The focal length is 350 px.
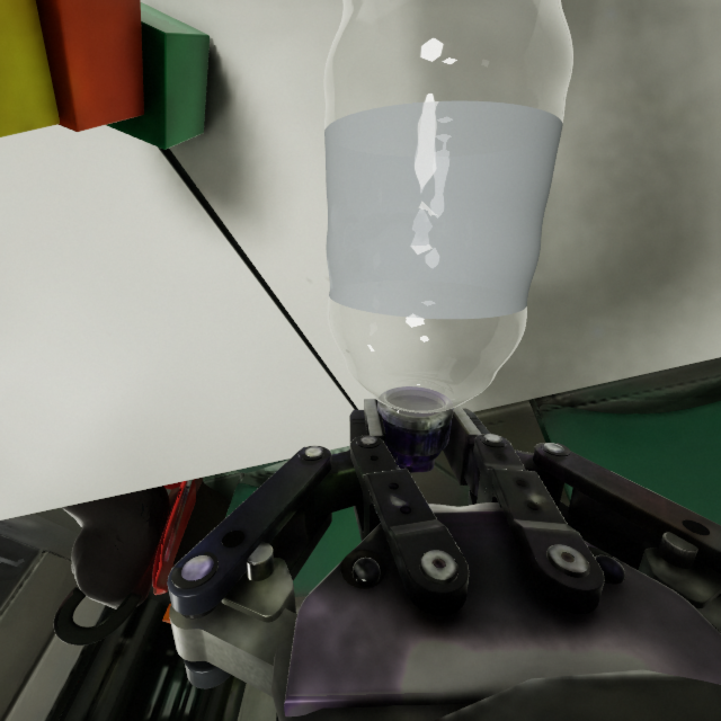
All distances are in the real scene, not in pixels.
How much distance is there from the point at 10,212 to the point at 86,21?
0.748ft

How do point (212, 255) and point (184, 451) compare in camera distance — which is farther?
point (184, 451)

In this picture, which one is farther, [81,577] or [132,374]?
[81,577]

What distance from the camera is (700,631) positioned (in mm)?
61

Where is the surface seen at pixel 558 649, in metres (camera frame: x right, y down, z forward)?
(0.033, 0.048, 0.058)

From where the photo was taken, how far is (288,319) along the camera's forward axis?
327 millimetres

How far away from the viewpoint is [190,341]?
1.156ft

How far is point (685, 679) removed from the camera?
0.034 metres

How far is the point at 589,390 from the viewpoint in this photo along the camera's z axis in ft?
2.678

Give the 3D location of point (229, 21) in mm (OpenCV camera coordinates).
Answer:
(-71, -184, 191)

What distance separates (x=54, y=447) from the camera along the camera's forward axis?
520 mm

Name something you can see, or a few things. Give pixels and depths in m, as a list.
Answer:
- clear plastic bottle (406, 257): 0.094 m
- green block (165, 55): 0.164 m
- red block (90, 87): 0.142 m

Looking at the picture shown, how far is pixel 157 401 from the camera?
16.66 inches

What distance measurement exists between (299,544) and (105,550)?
1093 millimetres

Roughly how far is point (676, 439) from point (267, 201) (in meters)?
0.770

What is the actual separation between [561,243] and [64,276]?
0.413m

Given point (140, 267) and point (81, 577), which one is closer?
point (140, 267)

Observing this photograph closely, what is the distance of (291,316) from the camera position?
1.049 feet
